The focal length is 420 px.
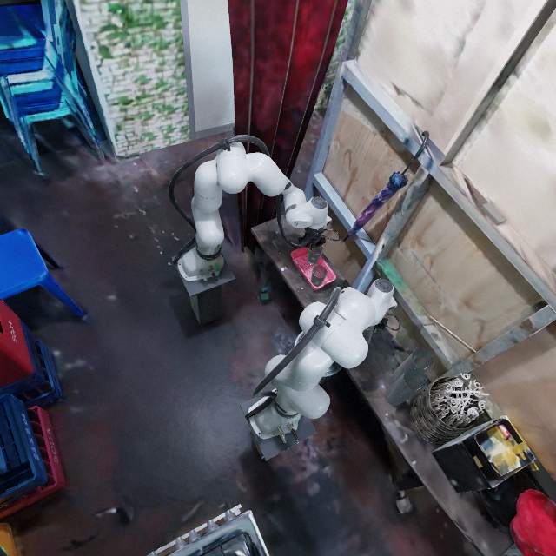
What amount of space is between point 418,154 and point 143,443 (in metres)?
1.81

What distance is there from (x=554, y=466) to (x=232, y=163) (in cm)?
158.9

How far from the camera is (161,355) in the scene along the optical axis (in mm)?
2292

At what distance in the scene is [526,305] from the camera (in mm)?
1369

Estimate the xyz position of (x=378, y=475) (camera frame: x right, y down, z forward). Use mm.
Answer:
(507, 999, 2098)

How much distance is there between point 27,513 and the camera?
6.071ft

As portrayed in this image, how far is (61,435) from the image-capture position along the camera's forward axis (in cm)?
202.8

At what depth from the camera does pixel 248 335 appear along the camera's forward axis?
94.97 inches

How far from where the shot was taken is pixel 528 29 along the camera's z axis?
3.367 feet

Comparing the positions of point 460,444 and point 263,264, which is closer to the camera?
point 460,444

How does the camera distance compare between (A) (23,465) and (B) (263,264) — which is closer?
(A) (23,465)

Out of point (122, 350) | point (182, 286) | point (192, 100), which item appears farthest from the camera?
point (192, 100)

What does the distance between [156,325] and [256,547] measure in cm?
143.9

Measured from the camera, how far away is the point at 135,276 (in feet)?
8.29

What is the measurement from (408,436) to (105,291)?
5.964 feet

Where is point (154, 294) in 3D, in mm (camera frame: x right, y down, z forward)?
(-740, 96, 2481)

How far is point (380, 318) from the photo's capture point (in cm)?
154.2
